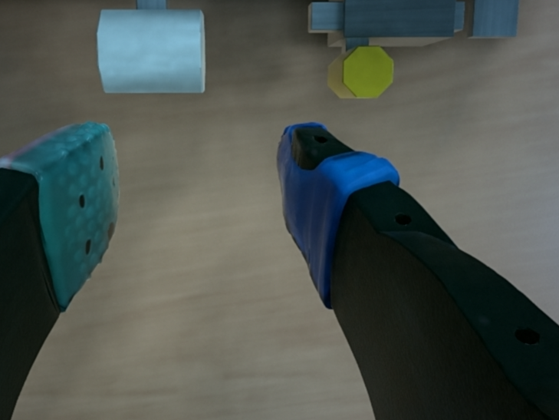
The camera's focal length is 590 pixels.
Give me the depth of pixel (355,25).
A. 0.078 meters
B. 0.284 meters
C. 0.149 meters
C
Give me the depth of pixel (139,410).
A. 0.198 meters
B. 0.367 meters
A
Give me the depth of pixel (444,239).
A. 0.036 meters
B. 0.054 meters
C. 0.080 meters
C
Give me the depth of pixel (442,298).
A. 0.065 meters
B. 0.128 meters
A
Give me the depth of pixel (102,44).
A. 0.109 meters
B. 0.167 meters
A
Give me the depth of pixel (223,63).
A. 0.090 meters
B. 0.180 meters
B
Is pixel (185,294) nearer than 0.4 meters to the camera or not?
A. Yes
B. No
A
